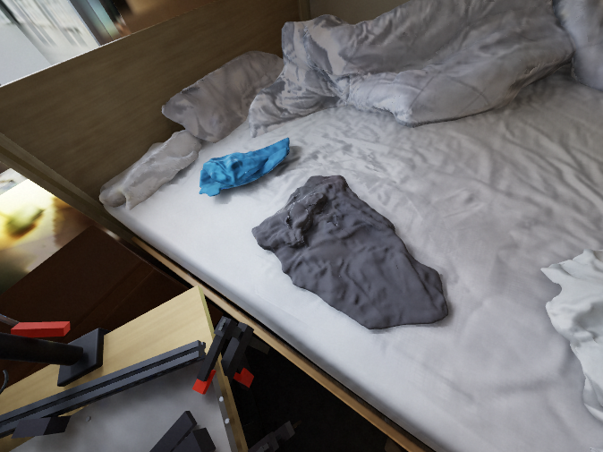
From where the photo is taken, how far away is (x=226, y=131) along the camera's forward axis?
3.079ft

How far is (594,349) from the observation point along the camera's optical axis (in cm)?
32.9

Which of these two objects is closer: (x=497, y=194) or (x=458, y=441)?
(x=458, y=441)

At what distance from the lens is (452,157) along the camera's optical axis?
683mm

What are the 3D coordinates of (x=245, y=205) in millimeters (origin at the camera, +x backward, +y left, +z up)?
(-687, 173, 61)

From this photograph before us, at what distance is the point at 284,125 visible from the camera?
0.93m

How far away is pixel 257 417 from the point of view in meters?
0.83

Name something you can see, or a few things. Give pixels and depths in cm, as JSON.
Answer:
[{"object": "dark gray shirt", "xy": [363, 243], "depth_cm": 53.7}, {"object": "crumpled duvet", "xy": [425, 47], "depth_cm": 84.6}, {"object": "crumpled pale bedding", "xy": [129, 186], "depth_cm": 75.5}, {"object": "blue shirt", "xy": [235, 163], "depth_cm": 69.6}]

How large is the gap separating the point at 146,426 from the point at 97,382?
0.11 meters

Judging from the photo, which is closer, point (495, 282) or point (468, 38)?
point (495, 282)

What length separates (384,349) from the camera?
40.5cm

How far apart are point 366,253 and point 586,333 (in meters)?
0.36

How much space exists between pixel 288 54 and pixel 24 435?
3.791 ft

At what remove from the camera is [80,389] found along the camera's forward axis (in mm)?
335

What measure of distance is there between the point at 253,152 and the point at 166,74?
0.52 metres

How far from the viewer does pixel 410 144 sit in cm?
74.6

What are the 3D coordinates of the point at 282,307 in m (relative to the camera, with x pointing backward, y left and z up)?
(-0.485, 0.043, -0.182)

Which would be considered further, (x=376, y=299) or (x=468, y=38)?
(x=468, y=38)
